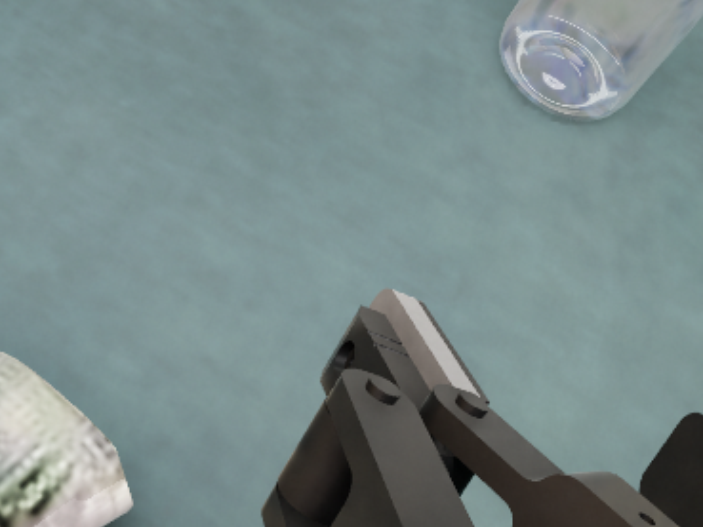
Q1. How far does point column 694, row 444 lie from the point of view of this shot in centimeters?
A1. 26.1 centimeters.

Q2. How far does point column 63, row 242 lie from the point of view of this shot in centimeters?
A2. 39.6 centimeters.

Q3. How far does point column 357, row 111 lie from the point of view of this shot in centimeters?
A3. 46.2 centimeters.

